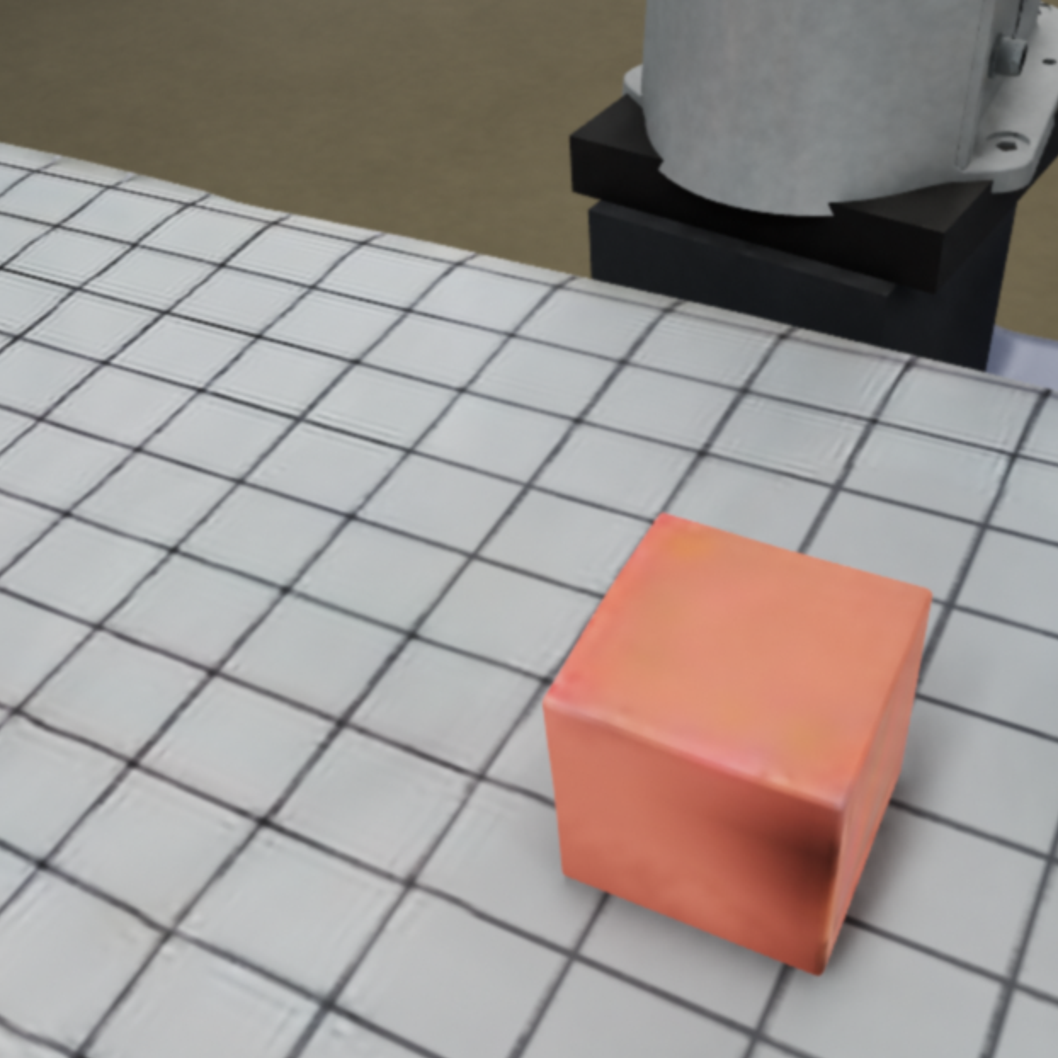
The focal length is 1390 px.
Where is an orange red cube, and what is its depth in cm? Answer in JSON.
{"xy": [718, 716], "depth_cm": 30.4}
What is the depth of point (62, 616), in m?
0.447
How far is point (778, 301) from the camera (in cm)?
57.4
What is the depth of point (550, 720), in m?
0.315
